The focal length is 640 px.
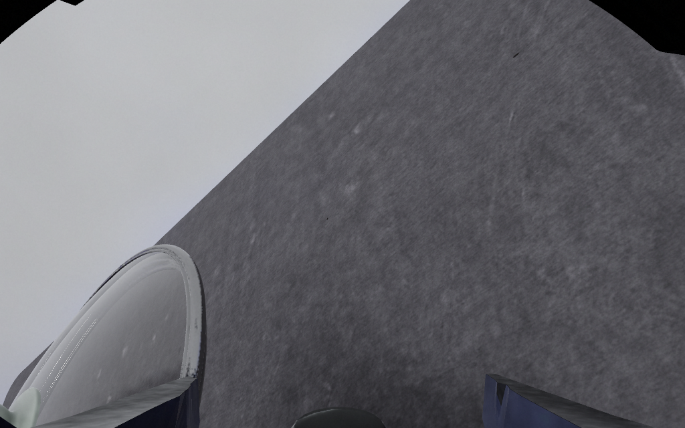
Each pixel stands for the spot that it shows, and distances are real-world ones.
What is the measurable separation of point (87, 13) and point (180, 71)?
120mm

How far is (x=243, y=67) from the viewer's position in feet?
2.56

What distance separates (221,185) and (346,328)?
1.388 ft

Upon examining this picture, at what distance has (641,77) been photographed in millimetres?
404

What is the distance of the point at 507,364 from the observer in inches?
14.44

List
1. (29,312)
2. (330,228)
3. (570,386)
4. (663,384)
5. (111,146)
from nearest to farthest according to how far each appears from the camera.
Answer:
(663,384) < (570,386) < (330,228) < (111,146) < (29,312)

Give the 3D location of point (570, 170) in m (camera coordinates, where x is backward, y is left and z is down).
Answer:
(-0.408, -0.146, -0.028)

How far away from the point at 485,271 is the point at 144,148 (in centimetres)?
57.8

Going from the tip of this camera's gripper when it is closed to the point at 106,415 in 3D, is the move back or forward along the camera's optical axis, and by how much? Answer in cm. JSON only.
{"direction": "back", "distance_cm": 3.6}

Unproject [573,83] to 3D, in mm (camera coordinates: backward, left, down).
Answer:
(-448, -163, -92)

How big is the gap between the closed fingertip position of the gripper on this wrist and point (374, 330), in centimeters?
33.5

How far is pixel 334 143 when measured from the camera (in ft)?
2.22

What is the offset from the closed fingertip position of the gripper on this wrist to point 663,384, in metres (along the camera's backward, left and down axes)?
(-0.158, -0.149, 0.038)

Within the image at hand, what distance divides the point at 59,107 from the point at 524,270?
2.122ft

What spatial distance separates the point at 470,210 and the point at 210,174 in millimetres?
513

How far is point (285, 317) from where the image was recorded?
570 mm

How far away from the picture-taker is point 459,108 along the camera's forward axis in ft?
1.76

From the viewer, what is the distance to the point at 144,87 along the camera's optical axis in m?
0.79

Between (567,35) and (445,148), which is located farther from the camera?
(445,148)

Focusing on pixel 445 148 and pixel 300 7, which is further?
pixel 300 7

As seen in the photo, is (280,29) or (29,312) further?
(29,312)

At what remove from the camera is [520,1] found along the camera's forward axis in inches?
21.73

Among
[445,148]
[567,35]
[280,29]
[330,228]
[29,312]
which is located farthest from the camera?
[29,312]

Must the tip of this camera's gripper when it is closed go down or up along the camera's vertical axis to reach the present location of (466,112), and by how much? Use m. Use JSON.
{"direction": "up", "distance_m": 0.126}

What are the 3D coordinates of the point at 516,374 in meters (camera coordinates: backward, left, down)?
(-0.359, -0.098, 0.091)

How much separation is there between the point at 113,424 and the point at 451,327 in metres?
0.34

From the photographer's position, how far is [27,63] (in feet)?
2.50
